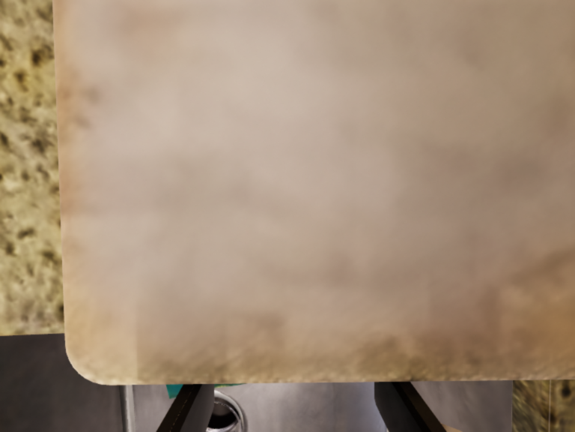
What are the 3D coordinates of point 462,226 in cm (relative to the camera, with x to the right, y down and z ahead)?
(6.4, 0.4, 6.5)

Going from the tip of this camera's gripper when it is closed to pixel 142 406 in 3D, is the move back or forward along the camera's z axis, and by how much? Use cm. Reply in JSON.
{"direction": "forward", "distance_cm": 17.1}

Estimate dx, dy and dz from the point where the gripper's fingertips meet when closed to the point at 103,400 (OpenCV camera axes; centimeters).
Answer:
(-24.0, 16.2, 13.9)

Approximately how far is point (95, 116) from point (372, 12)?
0.339 ft

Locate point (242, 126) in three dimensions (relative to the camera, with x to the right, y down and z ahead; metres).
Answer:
(-0.016, -0.032, 0.063)

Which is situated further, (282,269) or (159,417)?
(159,417)

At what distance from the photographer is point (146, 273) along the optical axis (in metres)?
0.064

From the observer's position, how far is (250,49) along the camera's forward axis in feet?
0.203

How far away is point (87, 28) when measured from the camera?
6.1cm

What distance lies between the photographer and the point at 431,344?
2.61 inches

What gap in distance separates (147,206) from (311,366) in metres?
0.083

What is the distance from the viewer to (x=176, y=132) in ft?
0.205

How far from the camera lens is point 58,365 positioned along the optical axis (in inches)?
7.38

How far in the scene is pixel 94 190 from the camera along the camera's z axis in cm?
6.3

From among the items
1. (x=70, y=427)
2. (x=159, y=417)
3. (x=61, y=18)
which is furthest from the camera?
(x=159, y=417)

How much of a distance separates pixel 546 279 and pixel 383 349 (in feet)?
0.216

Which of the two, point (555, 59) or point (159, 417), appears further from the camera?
point (159, 417)

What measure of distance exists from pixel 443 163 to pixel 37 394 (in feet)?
1.214

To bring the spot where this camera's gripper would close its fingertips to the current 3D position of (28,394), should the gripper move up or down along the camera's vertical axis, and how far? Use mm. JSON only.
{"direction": "down", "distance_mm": 91}

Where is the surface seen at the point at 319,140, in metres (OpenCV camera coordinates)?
(0.011, -0.027, 0.063)

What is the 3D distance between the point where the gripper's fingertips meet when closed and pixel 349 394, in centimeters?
27.4

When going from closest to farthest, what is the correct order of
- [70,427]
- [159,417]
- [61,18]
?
[61,18]
[70,427]
[159,417]

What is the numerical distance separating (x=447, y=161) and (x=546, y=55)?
0.051m

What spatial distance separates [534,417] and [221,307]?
208 mm

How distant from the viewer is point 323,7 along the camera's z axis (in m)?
0.062

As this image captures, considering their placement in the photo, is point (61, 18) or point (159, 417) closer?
point (61, 18)

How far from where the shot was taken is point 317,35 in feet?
0.204
